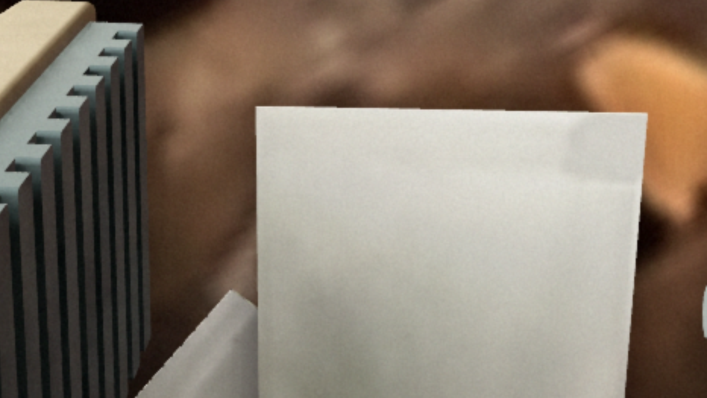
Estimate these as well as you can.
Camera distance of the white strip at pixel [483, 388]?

about 11.2 centimetres

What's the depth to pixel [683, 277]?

about 11.8 centimetres

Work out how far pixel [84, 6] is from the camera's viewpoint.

about 9.9 centimetres

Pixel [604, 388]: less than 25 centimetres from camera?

yes

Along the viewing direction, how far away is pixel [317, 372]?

about 11.2 centimetres

